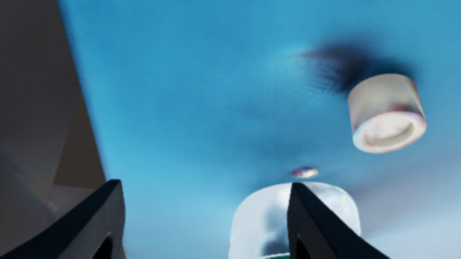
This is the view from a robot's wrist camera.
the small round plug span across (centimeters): 2.1
